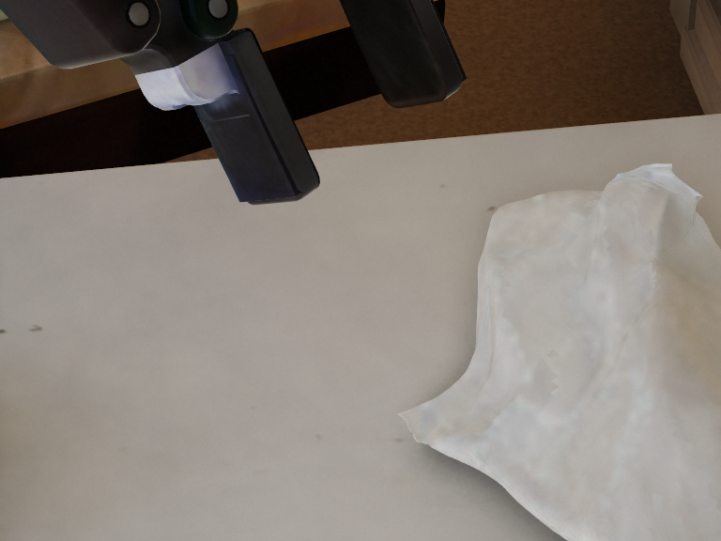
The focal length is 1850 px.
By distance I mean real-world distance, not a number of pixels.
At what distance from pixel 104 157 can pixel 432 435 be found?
0.594 m

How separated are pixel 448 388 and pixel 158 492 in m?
0.080

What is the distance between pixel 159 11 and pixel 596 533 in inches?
5.85

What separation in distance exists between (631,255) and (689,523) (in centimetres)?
8.1

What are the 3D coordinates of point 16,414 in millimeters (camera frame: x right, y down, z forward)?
(-88, 37, 476)

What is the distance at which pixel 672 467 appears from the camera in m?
0.411

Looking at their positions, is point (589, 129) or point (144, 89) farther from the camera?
point (589, 129)

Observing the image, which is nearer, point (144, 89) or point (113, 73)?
point (144, 89)

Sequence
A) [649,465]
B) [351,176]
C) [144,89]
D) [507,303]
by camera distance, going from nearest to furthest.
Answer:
1. [144,89]
2. [649,465]
3. [507,303]
4. [351,176]

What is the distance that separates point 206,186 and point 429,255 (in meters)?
0.074

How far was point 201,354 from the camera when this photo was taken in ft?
1.610

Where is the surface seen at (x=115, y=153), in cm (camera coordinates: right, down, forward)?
(-13.5, -6.4, 101.8)

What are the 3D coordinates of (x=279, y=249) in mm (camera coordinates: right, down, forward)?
(-23, -6, 523)

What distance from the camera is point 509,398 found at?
44.6cm

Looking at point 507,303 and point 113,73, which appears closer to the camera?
point 507,303

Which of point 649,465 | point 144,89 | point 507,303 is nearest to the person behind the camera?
point 144,89

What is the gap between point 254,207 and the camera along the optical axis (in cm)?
53.9

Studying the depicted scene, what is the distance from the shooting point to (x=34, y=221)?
53.8 centimetres

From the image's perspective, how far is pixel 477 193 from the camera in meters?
0.539

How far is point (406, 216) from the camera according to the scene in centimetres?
53.2

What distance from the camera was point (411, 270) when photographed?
20.22 inches

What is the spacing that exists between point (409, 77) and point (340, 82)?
0.644m

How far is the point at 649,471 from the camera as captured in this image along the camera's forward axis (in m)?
0.411
